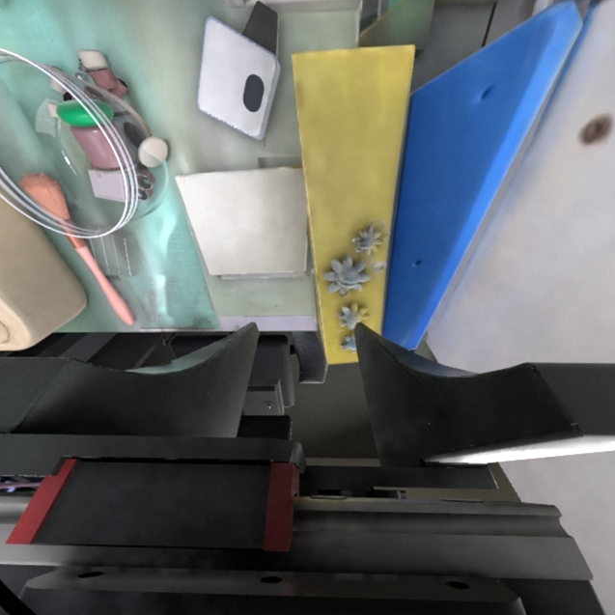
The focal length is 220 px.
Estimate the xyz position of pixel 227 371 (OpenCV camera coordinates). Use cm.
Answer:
(-3.7, 2.9, 10.3)

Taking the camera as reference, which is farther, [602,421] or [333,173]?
[333,173]

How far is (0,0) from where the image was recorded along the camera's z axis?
0.157m

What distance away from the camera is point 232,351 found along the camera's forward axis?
0.108m

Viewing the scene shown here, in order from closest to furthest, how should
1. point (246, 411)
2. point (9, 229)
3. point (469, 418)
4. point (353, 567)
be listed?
1. point (353, 567)
2. point (469, 418)
3. point (9, 229)
4. point (246, 411)

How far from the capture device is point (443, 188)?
15.2cm

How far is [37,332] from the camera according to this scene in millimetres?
244

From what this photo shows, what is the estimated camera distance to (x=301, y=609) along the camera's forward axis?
0.067 feet

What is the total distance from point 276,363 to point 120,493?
77.4 centimetres

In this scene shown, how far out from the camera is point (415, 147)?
140 mm

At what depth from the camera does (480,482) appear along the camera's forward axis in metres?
0.065

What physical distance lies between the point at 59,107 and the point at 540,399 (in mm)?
277

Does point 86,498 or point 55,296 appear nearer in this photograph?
point 86,498

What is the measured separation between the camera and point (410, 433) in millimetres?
75

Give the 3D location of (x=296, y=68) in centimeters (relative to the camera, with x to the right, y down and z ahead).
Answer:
(-0.6, -13.5, 12.3)

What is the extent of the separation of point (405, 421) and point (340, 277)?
128 millimetres

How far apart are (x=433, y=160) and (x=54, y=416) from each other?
199 mm
